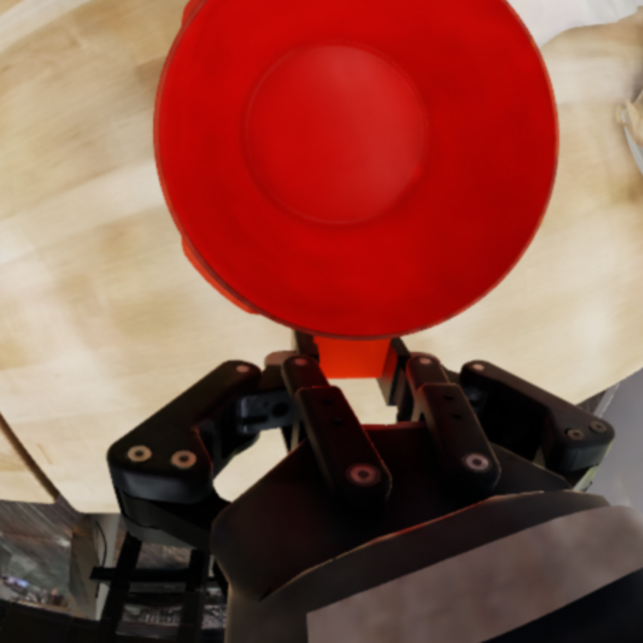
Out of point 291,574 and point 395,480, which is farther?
point 395,480

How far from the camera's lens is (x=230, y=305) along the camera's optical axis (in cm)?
23.1

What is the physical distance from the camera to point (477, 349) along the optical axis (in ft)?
0.877

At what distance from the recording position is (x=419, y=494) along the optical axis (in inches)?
3.03

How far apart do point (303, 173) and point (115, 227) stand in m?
0.114

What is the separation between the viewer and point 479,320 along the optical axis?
0.840ft

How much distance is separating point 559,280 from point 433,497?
239 millimetres

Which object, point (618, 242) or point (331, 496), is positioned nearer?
point (331, 496)

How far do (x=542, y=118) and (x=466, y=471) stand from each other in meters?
0.121

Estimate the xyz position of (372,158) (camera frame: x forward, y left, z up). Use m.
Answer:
(0.182, -0.027, 0.080)

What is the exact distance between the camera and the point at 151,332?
23.4 centimetres

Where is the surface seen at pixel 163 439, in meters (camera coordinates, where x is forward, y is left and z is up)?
(0.082, 0.035, -0.028)

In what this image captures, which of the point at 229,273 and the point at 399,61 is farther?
the point at 399,61

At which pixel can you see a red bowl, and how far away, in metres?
(327, 163), 0.181 metres

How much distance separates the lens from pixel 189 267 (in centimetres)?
21.7

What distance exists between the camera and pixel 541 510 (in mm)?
41

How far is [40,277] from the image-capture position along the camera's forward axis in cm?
20.8

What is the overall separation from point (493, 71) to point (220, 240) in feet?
0.423
